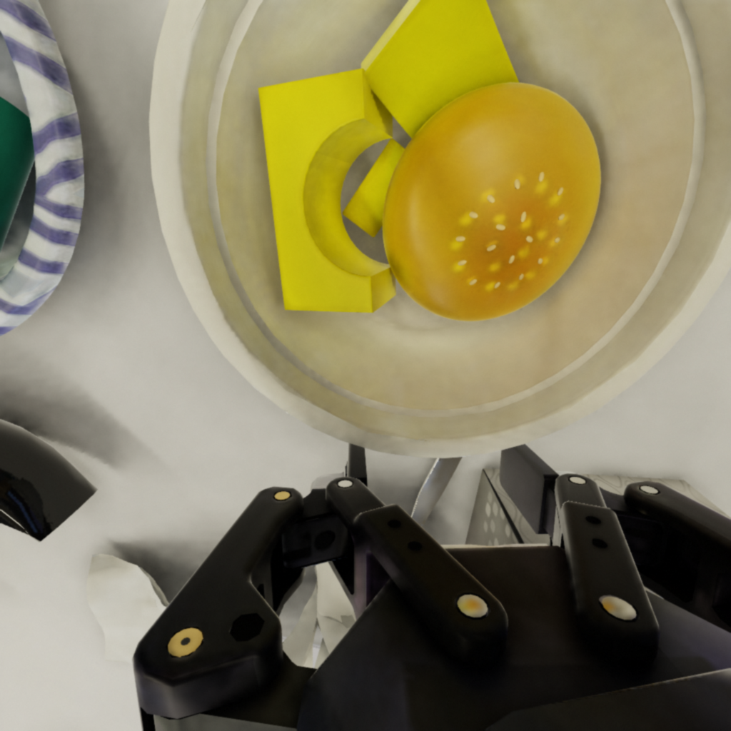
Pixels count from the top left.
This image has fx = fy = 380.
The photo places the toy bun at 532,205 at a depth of 0.112 m.
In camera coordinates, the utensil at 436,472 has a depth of 0.193 m.
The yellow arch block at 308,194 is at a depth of 0.112 m.
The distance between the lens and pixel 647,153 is 0.115 m.
